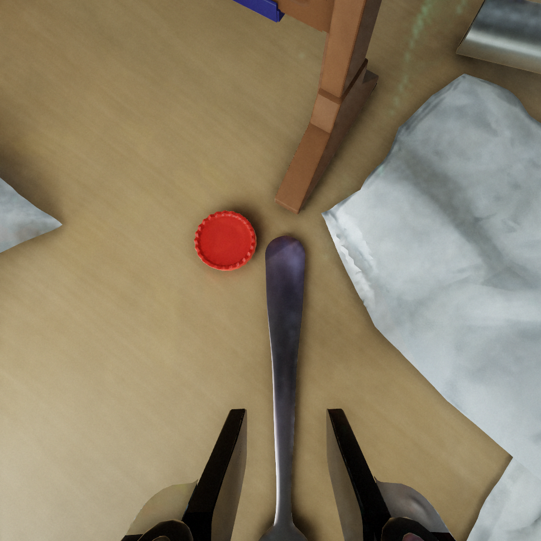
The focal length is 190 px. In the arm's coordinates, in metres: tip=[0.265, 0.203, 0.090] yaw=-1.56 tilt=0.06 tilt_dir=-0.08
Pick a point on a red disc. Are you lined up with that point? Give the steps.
Red disc: pixel (238, 243)
Where the gripper would land: (286, 407)
Gap right in the image: about -0.026 m
Gap up in the image: about 0.083 m
Image right, in the arm's axes = (cos(yaw), sin(yaw)) = (cos(-1.56), sin(-1.56)) = (0.011, -1.000)
Image up, in the arm's axes = (-sin(yaw), cos(yaw)) = (1.000, 0.011)
Move = gap right * image right + gap up * image up = -0.026 * (0.011, -1.000) + 0.083 * (1.000, 0.011) = (0.083, 0.027) m
Goal = tip + move = (0.265, 0.203) + (0.083, 0.027) = (0.348, 0.230) m
Distance to move = sqrt(0.083^2 + 0.027^2) = 0.087 m
Lined up (within 0.02 m)? 0.087 >= 0.02, so no
